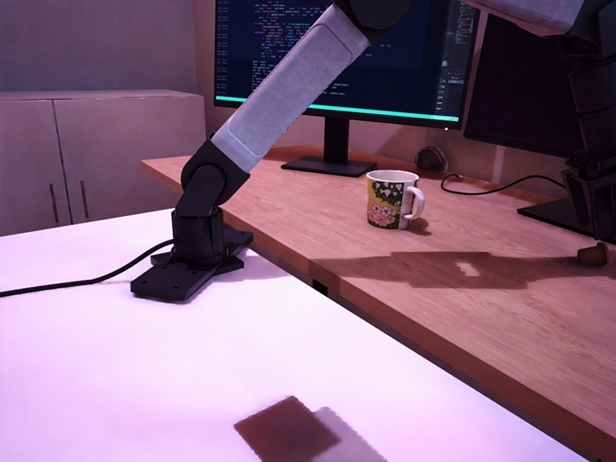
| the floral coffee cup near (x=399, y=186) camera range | 27.9 inches. |
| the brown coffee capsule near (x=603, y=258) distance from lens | 24.0 inches. |
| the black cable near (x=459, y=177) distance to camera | 42.5 inches. |
